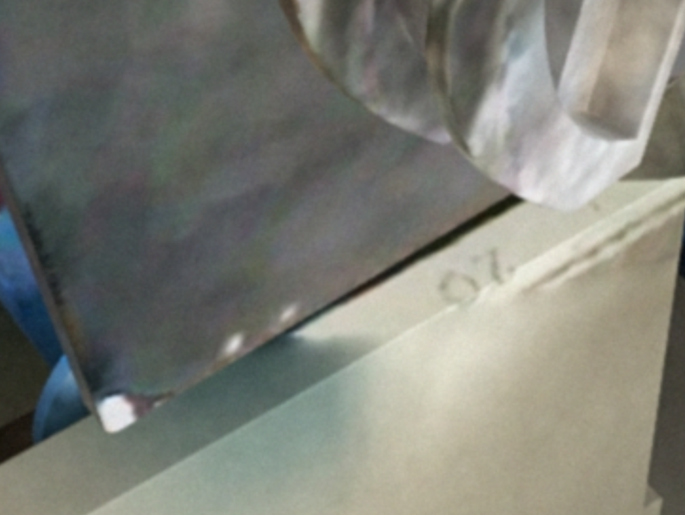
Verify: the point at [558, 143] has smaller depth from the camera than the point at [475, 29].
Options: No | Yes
No
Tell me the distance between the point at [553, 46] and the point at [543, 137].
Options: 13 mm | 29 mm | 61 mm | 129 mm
29 mm
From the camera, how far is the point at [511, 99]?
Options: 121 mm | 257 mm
257 mm
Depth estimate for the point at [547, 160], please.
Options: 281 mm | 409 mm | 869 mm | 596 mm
281 mm
